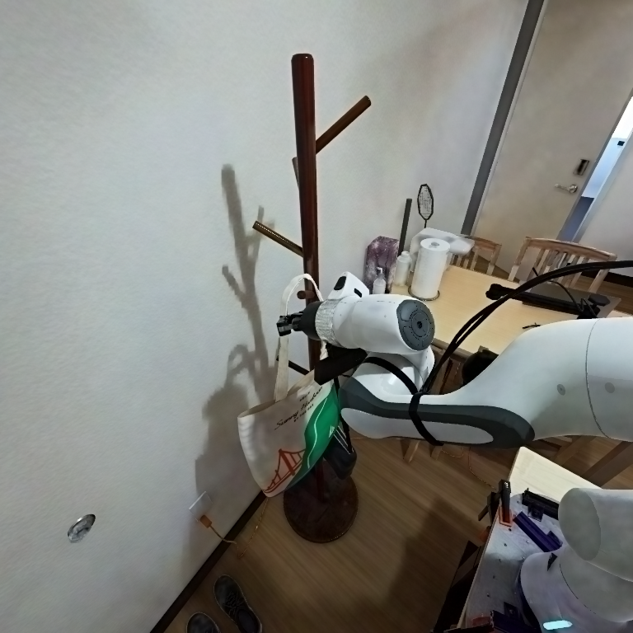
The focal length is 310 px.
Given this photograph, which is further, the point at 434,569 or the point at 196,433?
the point at 434,569

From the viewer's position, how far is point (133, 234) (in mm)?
600

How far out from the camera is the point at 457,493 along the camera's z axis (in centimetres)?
160.4

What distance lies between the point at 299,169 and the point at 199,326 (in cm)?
48.1

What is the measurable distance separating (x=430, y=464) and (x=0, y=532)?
1.736 meters

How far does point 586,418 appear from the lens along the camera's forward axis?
0.265 m

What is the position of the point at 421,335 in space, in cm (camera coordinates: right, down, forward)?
(13.9, 2.6, 40.6)

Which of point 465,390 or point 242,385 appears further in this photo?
point 242,385

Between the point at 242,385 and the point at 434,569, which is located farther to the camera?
the point at 434,569

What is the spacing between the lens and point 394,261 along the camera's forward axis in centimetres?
150.1

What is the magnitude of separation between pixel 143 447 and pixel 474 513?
1573 millimetres

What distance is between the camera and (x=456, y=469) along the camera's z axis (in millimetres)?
1699

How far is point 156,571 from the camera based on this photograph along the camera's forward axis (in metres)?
1.050

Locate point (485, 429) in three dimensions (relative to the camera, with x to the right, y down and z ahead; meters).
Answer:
(0.170, 0.113, 0.309)

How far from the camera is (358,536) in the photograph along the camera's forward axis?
1.464 meters

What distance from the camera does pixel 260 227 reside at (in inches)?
26.06

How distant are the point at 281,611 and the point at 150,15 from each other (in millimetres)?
1876
